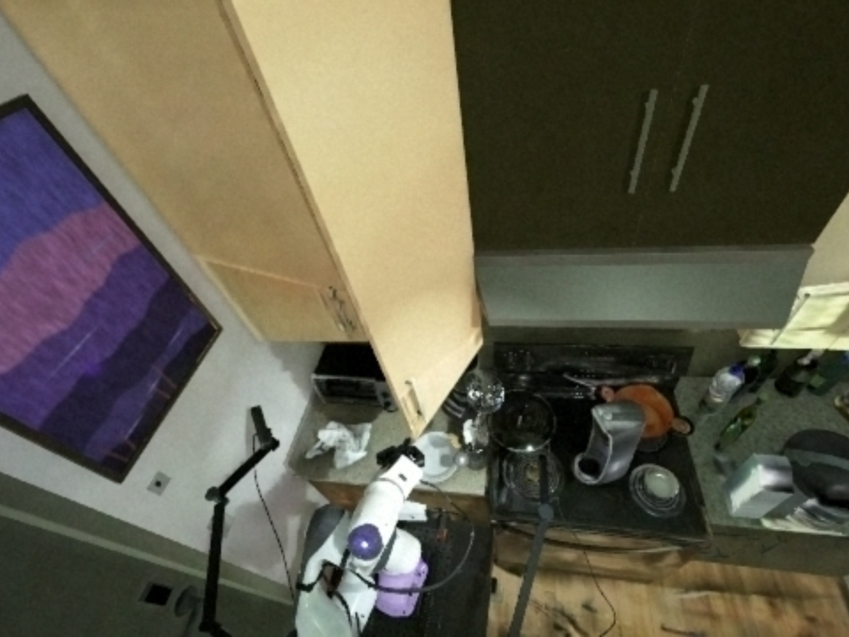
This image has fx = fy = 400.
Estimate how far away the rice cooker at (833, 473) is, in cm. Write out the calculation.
Physical size ≈ 30.4 cm
Opposite edges: (833, 431), (833, 529)
Apparent size = 529 − 431 = 98 px
Depth = focal length × physical size / apparent size = 400 × 30.4 / 98 = 124.1 cm
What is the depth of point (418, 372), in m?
1.015
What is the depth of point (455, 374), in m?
1.232
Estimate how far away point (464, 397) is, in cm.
172.4
